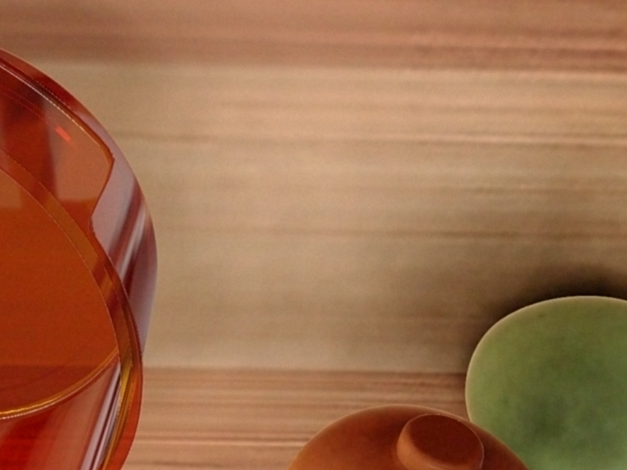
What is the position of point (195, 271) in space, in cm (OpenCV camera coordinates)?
(-2.1, 0.7, 17.0)

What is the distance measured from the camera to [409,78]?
0.508 feet

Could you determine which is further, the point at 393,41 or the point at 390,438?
the point at 393,41

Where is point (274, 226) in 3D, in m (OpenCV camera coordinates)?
(-0.007, -0.002, 0.166)

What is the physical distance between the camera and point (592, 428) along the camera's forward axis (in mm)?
142

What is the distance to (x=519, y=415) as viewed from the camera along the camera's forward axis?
0.147 meters

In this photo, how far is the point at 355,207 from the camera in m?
0.165

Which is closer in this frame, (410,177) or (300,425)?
(410,177)

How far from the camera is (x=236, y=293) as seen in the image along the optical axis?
0.565ft

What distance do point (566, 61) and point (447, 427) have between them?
0.252 feet

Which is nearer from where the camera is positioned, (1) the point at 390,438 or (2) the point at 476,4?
(1) the point at 390,438

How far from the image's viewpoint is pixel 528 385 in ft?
0.480

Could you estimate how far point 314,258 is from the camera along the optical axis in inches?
6.65

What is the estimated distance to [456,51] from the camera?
0.153 metres

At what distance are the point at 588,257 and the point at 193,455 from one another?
0.086 m

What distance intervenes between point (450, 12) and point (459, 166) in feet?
0.086

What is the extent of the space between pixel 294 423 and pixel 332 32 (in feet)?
0.253

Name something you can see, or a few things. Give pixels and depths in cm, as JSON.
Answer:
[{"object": "green toy fruit", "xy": [603, 357], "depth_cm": 14.5}]
